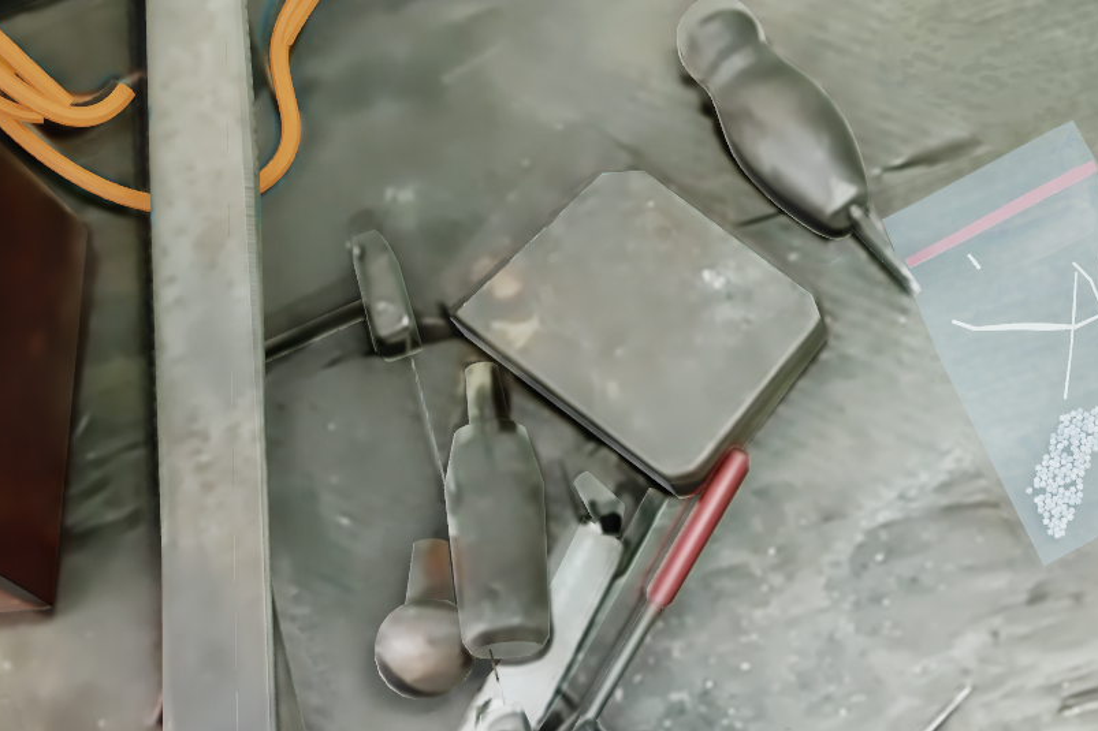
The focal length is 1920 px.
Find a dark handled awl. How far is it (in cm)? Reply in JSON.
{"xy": [826, 198], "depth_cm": 50.0}
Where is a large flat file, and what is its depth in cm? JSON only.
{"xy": [196, 290], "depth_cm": 50.0}
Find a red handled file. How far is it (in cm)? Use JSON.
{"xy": [673, 562], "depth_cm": 49.3}
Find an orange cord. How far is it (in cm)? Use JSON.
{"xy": [54, 105], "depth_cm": 53.9}
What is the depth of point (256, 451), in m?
0.489
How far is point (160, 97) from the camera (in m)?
0.512
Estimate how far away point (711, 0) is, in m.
0.522
